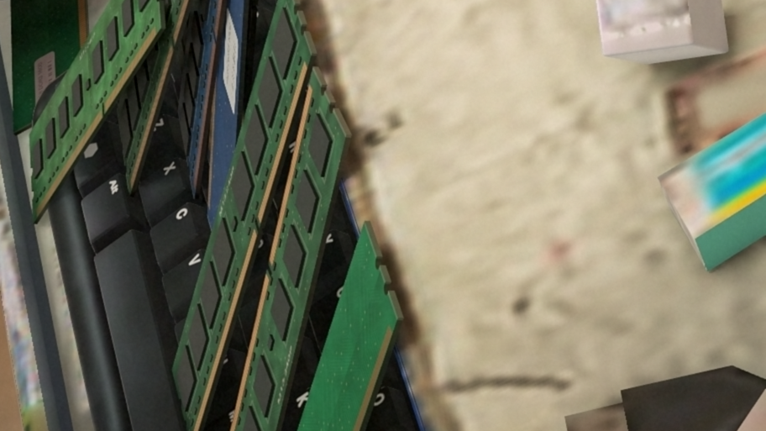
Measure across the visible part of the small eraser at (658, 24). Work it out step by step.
Real span ≈ 2.7 cm
Edge pixels: (599, 33), (723, 15)
Span in the image = √((723 − 599)² + (33 − 15)²) = 125 px
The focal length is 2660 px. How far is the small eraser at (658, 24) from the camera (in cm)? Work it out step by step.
Depth = focal length × real span / span in the image = 2660 × 2.7 / 125 = 57.5 cm
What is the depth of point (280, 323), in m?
0.619
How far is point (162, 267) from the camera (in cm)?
73.8
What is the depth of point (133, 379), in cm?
71.5
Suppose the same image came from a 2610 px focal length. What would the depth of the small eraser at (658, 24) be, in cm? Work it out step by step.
Depth = focal length × real span / span in the image = 2610 × 2.7 / 125 = 56.4 cm
